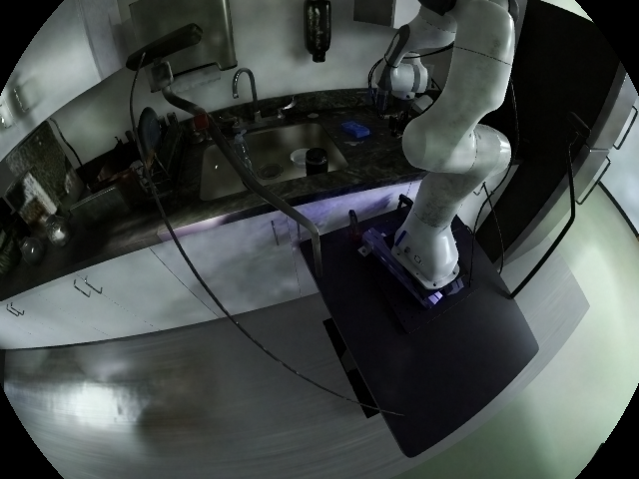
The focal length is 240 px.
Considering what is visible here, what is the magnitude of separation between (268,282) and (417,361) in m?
0.747

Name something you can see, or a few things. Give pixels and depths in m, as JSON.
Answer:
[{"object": "shiny rounded container", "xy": [57, 237], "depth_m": 0.556}]

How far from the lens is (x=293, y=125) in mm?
998

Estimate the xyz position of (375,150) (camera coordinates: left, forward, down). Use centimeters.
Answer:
(-21.7, 86.7, -34.3)

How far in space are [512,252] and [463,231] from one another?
0.871m

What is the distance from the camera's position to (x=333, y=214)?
84.5cm

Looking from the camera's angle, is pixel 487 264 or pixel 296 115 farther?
pixel 296 115

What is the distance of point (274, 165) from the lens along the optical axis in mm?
1054

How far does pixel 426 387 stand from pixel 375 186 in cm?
63.1

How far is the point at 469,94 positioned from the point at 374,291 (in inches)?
21.13

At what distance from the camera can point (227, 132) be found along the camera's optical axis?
98.2 cm

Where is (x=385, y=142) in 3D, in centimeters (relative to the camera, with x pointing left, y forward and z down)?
(-27.1, 90.6, -39.7)

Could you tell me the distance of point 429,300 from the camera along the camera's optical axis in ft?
1.888

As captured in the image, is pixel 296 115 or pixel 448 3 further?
pixel 296 115

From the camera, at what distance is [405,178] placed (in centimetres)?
79.3

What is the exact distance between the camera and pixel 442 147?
356mm

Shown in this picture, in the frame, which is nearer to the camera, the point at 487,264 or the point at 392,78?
the point at 392,78

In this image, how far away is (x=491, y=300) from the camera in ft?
2.021
